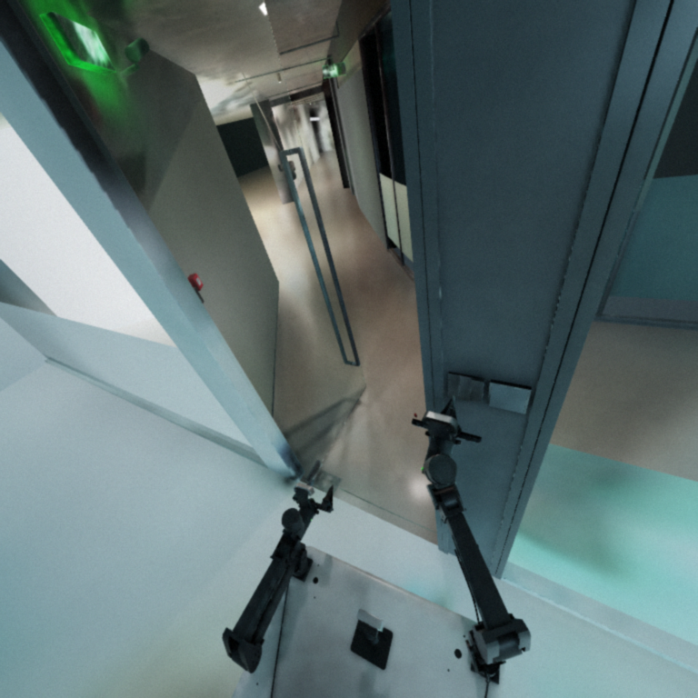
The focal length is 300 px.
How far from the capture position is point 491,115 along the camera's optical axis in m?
0.413

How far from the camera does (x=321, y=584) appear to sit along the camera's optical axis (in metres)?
1.015

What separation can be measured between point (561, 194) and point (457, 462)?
33.30 inches

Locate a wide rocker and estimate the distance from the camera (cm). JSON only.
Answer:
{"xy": [519, 397], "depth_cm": 69.2}

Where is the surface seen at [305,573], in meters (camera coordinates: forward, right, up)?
(1.036, -0.151, -0.783)

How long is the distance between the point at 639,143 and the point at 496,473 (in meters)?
0.883

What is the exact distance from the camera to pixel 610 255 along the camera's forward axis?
44.3 centimetres

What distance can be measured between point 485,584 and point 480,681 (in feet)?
1.566

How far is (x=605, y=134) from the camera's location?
1.204 feet

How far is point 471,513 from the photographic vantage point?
1.208 m

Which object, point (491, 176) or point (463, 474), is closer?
point (491, 176)

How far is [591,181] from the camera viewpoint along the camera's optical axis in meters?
0.400

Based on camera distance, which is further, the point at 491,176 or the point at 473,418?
the point at 473,418

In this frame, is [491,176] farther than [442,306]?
No

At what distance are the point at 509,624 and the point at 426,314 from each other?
0.598 meters

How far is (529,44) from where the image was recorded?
1.170 feet

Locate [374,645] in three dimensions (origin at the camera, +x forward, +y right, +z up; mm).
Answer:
(873, 76, -873)

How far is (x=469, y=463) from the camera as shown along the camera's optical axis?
987 mm
